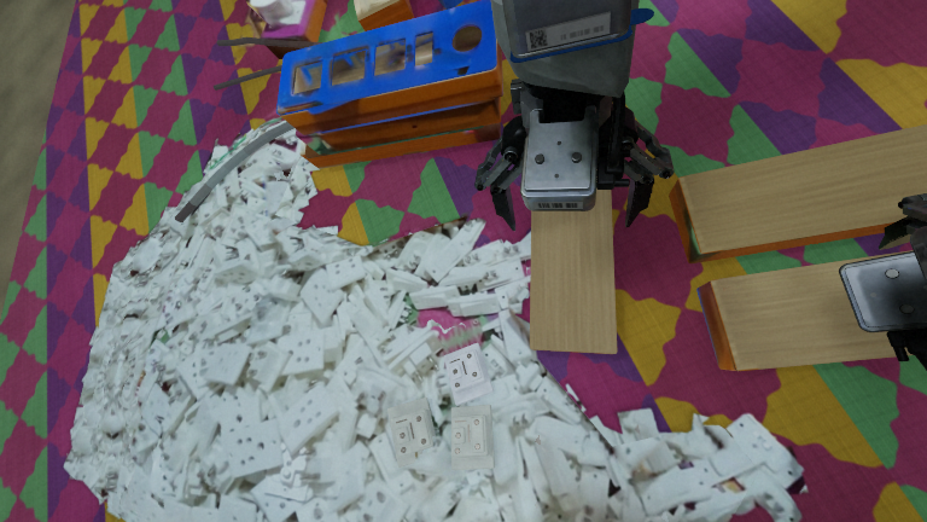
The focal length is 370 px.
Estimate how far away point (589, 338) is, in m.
0.338
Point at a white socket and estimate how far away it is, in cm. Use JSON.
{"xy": [465, 376], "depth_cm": 36.6}
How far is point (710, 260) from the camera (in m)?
0.358
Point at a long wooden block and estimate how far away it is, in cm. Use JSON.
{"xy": [555, 309], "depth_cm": 35.2}
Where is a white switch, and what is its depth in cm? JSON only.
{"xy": [473, 429], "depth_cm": 33.9}
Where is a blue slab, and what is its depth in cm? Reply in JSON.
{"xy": [442, 32], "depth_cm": 35.9}
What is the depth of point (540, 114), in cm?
22.3
